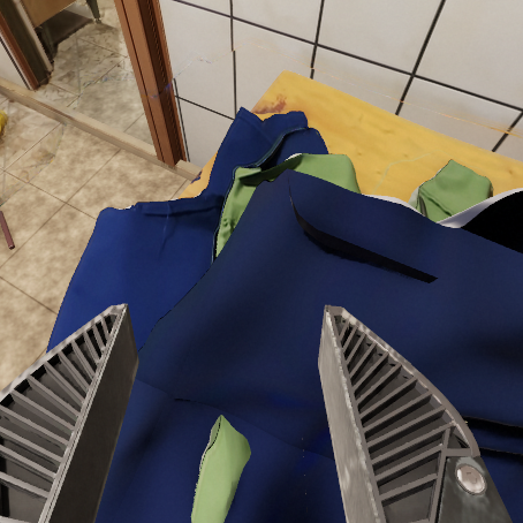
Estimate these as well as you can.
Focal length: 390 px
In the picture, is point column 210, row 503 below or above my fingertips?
below

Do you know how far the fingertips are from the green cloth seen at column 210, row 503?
approx. 17.0 cm

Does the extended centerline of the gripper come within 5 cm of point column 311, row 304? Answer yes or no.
no

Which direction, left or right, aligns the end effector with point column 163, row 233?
left

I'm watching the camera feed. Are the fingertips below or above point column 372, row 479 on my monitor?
above

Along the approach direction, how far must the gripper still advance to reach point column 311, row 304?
approx. 7.8 cm

